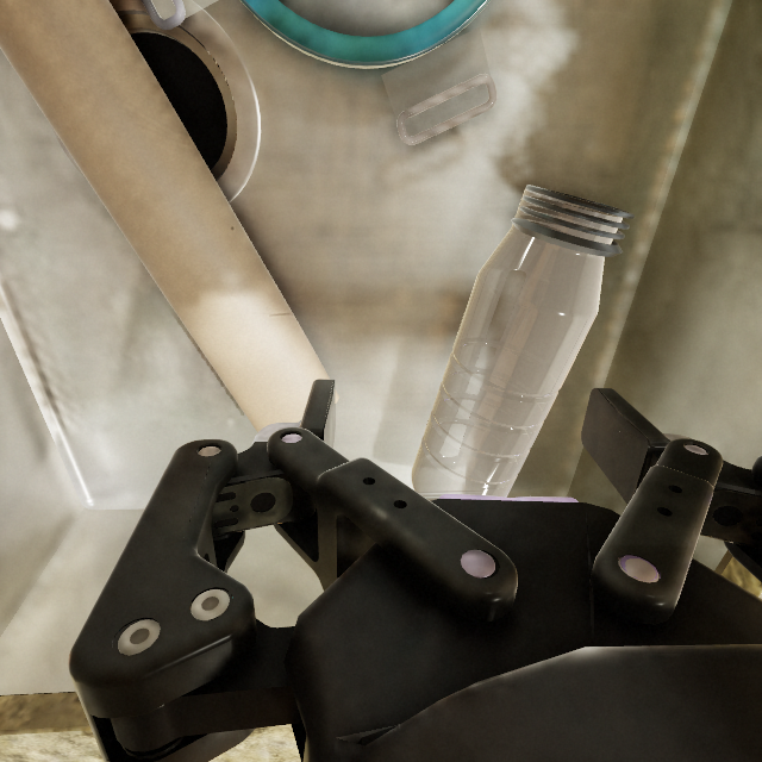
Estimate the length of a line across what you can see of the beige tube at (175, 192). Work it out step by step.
Actual size: about 5.3 cm
Endpoints: (120, 230), (210, 170)
Size in the image = sqrt((210 - 120)^2 + (230 - 170)^2) = 108 px
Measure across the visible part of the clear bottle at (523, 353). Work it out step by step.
Actual size: about 6.5 cm
Endpoints: (459, 328), (568, 372)
Size in the image = sqrt((568 - 459)^2 + (372 - 328)^2) = 118 px
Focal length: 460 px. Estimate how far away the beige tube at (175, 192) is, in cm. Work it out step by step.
Distance from the camera = focal length * actual size / size in the image = 460 * 5.3 / 108 = 22.6 cm
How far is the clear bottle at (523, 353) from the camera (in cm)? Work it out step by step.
Distance from the camera = focal length * actual size / size in the image = 460 * 6.5 / 118 = 25.3 cm
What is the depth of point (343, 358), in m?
0.311
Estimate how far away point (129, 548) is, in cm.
7.9
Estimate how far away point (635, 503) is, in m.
0.087
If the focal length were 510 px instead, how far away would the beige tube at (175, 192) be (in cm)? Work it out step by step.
Distance from the camera = focal length * actual size / size in the image = 510 * 5.3 / 108 = 25.0 cm
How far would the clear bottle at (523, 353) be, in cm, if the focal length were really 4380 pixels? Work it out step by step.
Distance from the camera = focal length * actual size / size in the image = 4380 * 6.5 / 118 = 241.3 cm
